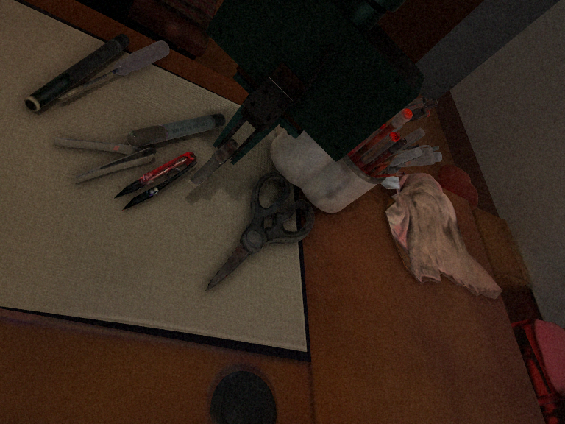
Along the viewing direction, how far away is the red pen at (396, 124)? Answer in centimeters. 39.5
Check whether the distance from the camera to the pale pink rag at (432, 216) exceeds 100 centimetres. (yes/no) no
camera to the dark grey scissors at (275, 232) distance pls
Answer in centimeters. 45.7
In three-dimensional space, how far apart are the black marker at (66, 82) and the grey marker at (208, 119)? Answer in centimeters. 14.3
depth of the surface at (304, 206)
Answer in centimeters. 50.9
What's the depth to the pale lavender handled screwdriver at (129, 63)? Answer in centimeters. 44.7
